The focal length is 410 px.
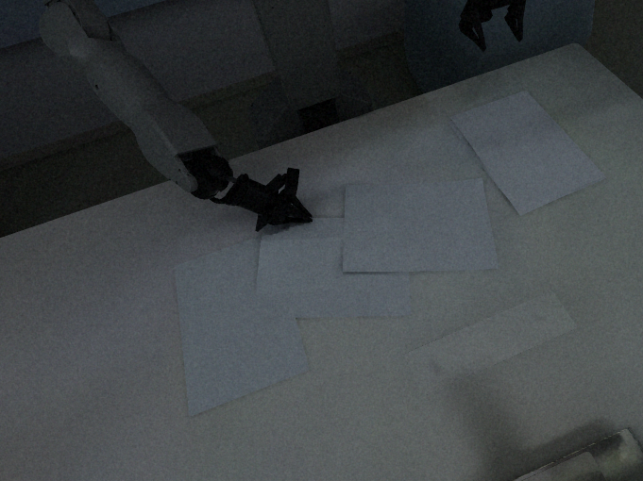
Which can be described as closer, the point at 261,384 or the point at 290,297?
the point at 261,384

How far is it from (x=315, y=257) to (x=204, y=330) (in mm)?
245

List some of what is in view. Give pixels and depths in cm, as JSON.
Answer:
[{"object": "paper sheet", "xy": [300, 248], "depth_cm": 83.9}, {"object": "white printing paper", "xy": [219, 373], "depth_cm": 76.6}]

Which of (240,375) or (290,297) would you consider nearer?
(240,375)

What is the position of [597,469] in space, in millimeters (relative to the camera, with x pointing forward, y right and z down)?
(568, 389, 319)

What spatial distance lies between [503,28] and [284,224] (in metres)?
1.064

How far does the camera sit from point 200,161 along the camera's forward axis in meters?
0.729

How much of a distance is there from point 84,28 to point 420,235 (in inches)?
30.13

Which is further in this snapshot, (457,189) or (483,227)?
(457,189)

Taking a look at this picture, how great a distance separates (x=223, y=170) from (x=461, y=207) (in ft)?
1.558

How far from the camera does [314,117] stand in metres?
1.348

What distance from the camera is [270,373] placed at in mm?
747

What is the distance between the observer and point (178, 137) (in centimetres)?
73.6

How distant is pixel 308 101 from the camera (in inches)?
49.74

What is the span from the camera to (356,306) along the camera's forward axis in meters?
0.772

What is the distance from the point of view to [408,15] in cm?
170.2

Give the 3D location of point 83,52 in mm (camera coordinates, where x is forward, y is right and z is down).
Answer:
(797, -441, -357)

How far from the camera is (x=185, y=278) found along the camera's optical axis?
0.872m
